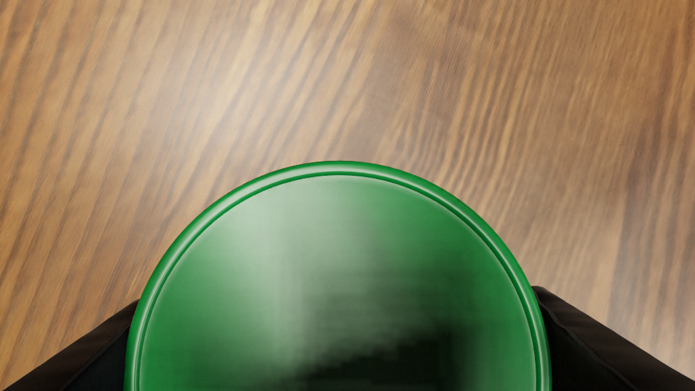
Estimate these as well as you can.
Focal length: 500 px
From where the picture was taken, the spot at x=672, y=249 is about 19.5cm away.
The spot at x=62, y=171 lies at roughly 18.8cm from the camera.
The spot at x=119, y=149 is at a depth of 19.0cm.
